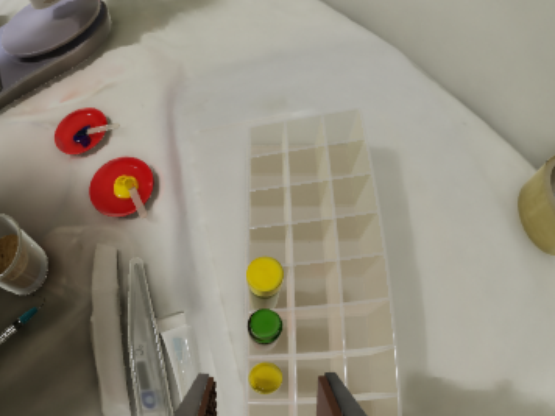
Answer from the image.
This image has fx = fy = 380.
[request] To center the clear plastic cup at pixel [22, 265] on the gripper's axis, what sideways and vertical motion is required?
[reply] left 7.2 inches and up 1.3 inches
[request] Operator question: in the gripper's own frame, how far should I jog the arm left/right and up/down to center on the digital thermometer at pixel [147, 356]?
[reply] left 3.3 inches and down 1.1 inches
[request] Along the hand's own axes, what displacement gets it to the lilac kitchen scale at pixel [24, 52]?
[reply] left 11.1 inches, up 10.2 inches and forward 8.5 inches
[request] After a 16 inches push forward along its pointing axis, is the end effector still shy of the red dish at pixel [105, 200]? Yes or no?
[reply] no
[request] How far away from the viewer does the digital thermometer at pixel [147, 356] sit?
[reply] 9.6 inches
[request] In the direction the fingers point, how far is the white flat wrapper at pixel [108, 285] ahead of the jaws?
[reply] 5.5 inches
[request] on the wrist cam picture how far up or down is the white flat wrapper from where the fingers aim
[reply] up 0.7 inches
